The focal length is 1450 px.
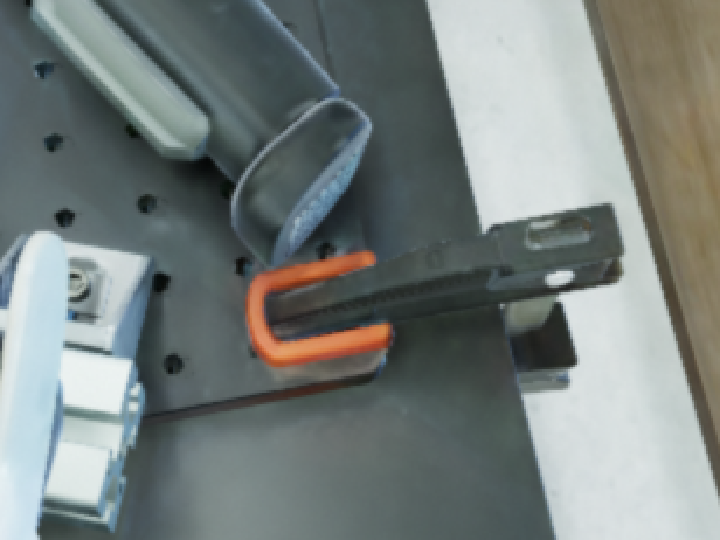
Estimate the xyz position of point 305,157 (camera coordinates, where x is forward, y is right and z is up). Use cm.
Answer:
(38.9, -1.5, 3.0)

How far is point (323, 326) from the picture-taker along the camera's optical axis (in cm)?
41.6

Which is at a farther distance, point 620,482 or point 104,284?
point 620,482

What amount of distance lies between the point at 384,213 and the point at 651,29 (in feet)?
0.562

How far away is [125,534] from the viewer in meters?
0.418

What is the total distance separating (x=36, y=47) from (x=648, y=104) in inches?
9.25

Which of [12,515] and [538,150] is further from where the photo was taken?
[538,150]

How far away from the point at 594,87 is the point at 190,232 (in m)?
0.953

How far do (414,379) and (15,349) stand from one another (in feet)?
0.579

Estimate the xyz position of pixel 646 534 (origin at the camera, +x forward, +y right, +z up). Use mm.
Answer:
(1206, 233, -215)

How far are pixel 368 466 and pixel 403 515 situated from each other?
1.7 centimetres

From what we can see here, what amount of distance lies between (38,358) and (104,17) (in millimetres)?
147

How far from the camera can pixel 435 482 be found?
42.7cm

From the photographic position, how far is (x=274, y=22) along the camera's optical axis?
414mm

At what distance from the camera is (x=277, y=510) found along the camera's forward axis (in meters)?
0.422

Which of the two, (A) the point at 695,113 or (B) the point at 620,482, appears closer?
(A) the point at 695,113

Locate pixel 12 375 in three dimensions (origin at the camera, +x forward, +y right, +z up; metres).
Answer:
(0.282, -0.067, -0.020)

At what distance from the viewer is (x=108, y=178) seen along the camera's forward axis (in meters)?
0.439

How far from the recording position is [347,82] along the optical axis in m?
0.467

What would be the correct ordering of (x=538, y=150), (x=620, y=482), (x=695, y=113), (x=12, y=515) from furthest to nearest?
(x=538, y=150) → (x=620, y=482) → (x=695, y=113) → (x=12, y=515)

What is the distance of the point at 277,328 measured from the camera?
1.364 feet

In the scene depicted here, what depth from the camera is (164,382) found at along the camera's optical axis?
1.376 ft

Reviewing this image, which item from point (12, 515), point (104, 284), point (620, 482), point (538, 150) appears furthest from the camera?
point (538, 150)
